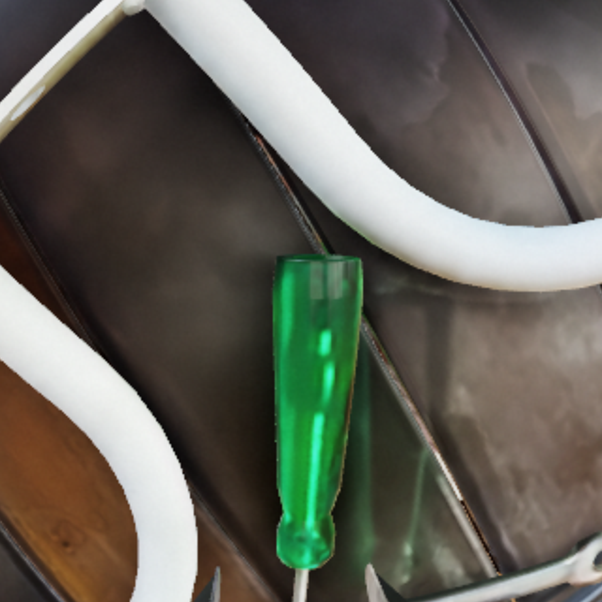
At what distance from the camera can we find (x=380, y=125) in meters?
0.173

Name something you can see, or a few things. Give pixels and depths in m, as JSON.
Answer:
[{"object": "silver combination wrench", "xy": [578, 559], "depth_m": 0.197}, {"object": "green handled screwdriver", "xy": [318, 435], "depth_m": 0.170}]

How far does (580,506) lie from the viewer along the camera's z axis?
198mm

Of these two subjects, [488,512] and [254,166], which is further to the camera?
[488,512]

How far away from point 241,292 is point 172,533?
80 millimetres

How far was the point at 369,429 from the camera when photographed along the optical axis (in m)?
0.187

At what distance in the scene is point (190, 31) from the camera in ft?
0.419

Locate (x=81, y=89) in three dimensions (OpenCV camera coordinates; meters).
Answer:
(-0.069, -0.068, 0.166)

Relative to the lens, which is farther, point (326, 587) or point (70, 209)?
point (326, 587)

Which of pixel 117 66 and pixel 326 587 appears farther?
pixel 326 587

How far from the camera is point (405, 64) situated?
17.1 centimetres

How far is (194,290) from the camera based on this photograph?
0.178m

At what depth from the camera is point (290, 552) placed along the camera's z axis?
17.9 centimetres

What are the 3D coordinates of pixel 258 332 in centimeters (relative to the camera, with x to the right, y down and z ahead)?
(-1.3, 1.0, 18.1)

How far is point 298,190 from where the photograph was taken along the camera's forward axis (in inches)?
6.87

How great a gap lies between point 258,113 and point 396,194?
4.3 centimetres

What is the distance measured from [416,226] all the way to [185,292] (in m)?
0.074

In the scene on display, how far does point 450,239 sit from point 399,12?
0.077 metres
